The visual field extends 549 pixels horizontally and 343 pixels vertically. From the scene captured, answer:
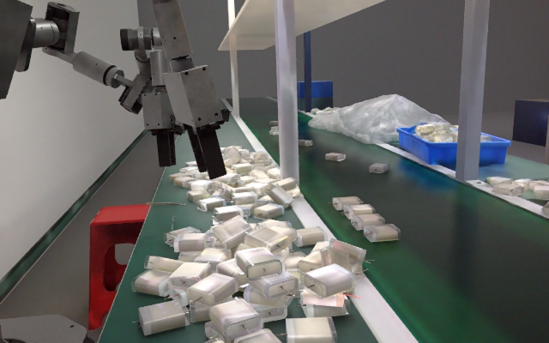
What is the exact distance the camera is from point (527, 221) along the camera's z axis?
86.2 centimetres

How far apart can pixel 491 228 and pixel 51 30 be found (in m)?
1.25

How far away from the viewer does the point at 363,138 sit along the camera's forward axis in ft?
5.97

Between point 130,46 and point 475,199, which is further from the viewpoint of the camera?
point 130,46

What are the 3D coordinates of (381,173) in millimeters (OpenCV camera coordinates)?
(292, 6, 1290)

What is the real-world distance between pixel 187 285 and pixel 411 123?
4.775 feet

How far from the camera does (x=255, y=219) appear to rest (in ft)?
3.04

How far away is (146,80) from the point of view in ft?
4.43

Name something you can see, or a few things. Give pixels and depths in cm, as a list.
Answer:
- white rounded block (259,267): 53.6 cm
- translucent plastic bag (347,121): 211.2 cm
- stand pole (283,36): 102.5 cm
- white rectangular block (206,203): 98.1 cm
- blue plastic tray (411,142): 153.4 cm

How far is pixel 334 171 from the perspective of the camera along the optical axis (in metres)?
1.33

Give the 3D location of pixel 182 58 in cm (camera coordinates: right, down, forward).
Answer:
(-14.3, -17.5, 73.0)

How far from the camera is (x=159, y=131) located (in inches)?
44.18

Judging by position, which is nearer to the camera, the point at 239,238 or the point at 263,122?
the point at 239,238

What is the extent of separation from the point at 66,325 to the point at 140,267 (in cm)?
86.1

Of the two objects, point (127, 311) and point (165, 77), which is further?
point (165, 77)

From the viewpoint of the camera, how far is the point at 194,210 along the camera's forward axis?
998 mm

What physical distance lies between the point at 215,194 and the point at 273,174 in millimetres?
185

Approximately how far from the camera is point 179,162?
5.071ft
